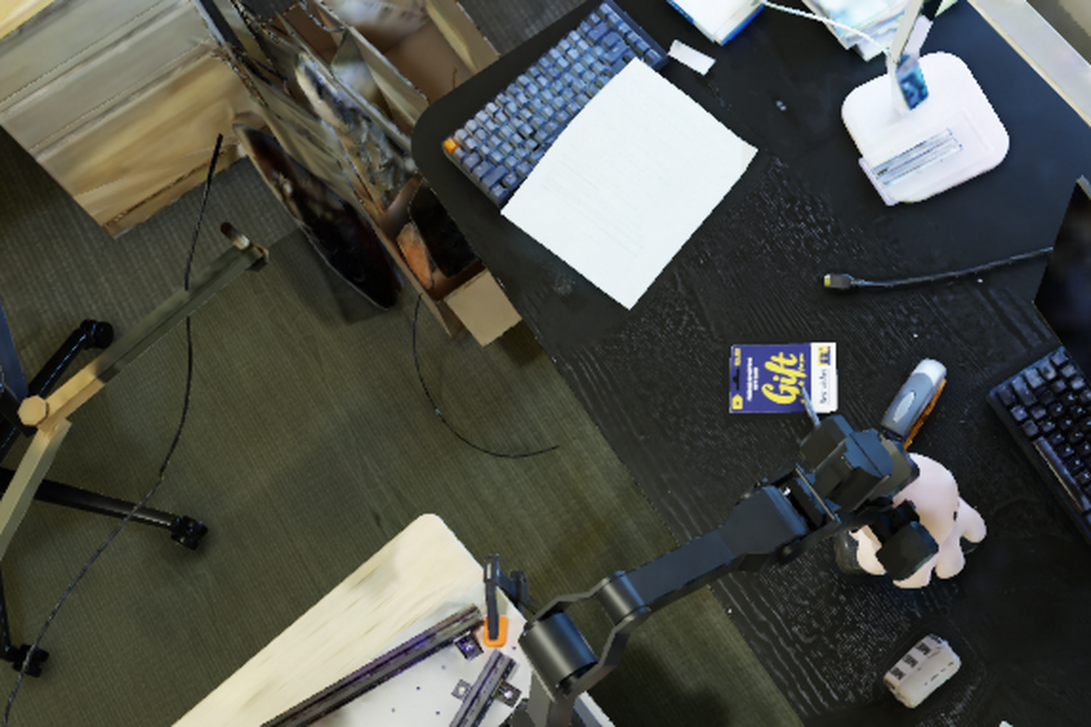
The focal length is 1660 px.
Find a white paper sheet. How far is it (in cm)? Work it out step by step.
Location: (644, 204)
Edges: (567, 263), (692, 101)
Size in the image = √((692 - 567)² + (263 - 101)²) = 205 px
Physical size ≈ 28.3 cm
Distance from the camera = focal length · physical size / size in the image = 1660 · 28.3 / 205 = 229.2 cm
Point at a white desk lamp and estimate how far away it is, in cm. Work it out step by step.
Location: (930, 90)
Edges: (849, 134), (971, 74)
Size in the image = √((971 - 849)² + (134 - 74)²) = 136 px
Physical size ≈ 17.8 cm
Distance from the camera = focal length · physical size / size in the image = 1660 · 17.8 / 136 = 217.3 cm
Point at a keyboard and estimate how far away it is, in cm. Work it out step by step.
Location: (553, 78)
Edges: (469, 178), (639, 27)
Size in the image = √((639 - 469)² + (178 - 27)²) = 227 px
Physical size ≈ 31.9 cm
Distance from the camera = focal length · physical size / size in the image = 1660 · 31.9 / 227 = 233.3 cm
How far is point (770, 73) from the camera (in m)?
2.266
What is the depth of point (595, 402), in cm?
216.1
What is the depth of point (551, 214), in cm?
223.0
